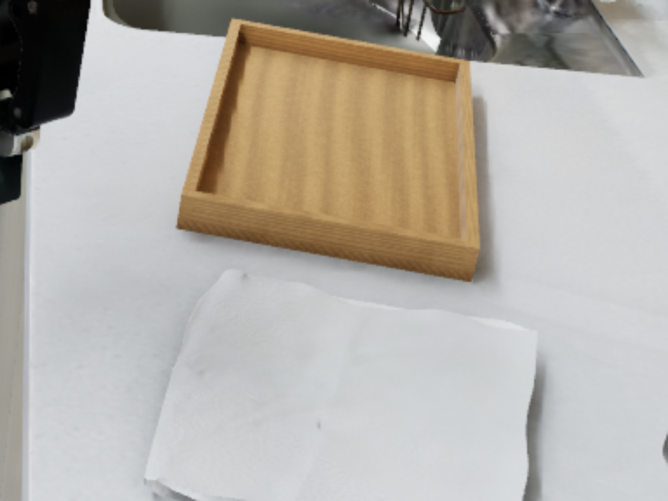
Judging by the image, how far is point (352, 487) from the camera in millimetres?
839

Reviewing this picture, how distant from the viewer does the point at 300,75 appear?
1273 mm

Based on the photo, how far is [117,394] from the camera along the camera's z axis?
892 mm

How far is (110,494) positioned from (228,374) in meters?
0.117

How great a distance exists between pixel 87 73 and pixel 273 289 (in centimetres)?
32.0

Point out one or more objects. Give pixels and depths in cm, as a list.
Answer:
- white serviette (333, 460): 85.6 cm
- wooden tray (465, 100): 124.5 cm

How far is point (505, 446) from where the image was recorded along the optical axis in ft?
2.921

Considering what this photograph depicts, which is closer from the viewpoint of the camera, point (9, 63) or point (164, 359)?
point (9, 63)

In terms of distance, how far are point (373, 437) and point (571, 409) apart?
0.137 m

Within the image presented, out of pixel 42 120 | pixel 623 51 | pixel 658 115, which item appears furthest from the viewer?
pixel 623 51

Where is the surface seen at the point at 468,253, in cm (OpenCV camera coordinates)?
(8.4, 0.2, 105.2)

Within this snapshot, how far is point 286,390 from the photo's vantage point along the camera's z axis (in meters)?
0.905

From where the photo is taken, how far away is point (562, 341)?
102.0 cm

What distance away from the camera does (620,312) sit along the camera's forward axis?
1.064 metres

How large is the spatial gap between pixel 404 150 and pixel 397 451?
14.23 inches

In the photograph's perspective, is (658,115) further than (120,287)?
Yes

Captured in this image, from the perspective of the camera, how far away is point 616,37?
58.54 inches

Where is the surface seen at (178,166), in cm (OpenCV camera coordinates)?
(-10.6, -5.7, 112.8)
